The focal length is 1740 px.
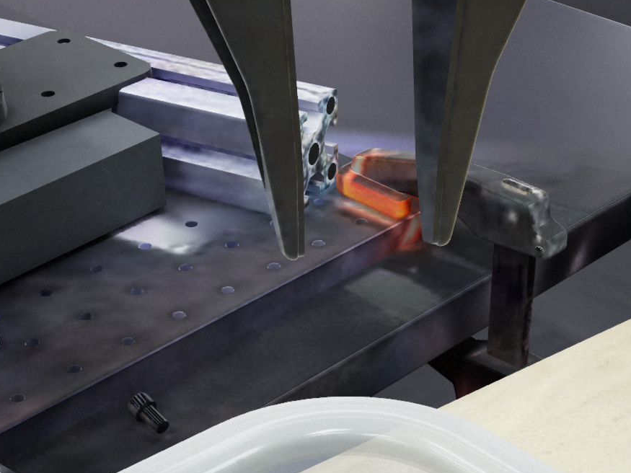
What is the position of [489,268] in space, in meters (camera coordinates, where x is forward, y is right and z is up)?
(0.726, 0.073, -0.013)

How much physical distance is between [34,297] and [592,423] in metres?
0.23

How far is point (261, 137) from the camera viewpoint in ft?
0.87

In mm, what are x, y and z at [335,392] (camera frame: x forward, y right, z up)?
(672, 8, -60)

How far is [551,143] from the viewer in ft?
2.71

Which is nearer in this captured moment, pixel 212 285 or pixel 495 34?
pixel 495 34

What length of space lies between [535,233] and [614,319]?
1.45 meters

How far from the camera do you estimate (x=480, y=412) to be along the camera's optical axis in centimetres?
60.1

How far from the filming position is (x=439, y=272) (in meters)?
0.72

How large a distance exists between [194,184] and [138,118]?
0.04m

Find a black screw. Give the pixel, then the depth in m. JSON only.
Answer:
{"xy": [142, 407], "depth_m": 0.631}

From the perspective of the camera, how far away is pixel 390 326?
2.262 ft

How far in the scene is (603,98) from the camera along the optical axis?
86.8cm

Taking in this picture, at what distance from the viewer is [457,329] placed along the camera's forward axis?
0.72 meters

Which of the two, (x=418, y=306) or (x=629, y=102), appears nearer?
(x=418, y=306)

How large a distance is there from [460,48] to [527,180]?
1.780ft

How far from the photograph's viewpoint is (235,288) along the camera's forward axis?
2.270 ft

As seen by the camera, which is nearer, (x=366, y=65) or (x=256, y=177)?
(x=256, y=177)
